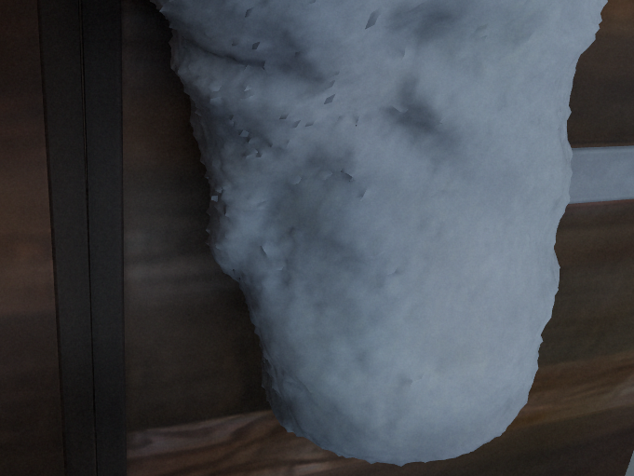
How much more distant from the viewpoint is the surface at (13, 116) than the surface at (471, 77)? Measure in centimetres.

5.5cm

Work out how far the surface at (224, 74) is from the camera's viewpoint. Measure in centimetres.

18.3cm

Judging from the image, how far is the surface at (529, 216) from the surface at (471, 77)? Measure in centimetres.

4.5cm

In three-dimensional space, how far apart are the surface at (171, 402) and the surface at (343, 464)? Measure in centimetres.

9.2cm

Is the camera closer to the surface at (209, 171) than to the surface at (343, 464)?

Yes

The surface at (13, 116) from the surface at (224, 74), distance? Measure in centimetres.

8.6cm

